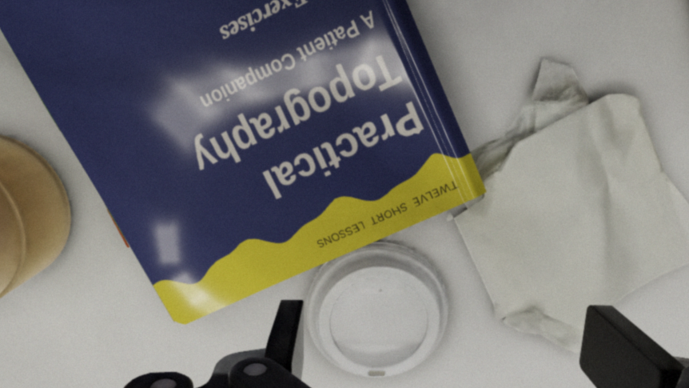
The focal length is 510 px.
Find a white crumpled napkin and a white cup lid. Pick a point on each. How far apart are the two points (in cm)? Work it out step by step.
White crumpled napkin: pixel (551, 272), depth ~ 30.6 cm
White cup lid: pixel (396, 290), depth ~ 30.6 cm
Gap in the image plane ~ 9.4 cm
Depth gap = 30.6 - 30.6 = 0.0 cm
Distance = sqrt(gap in the image plane**2 + depth gap**2) = sqrt(9.4**2 + 0.0**2) = 9.4 cm
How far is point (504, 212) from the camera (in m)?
0.302
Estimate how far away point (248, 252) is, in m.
0.274
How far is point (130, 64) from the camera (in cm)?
25.0
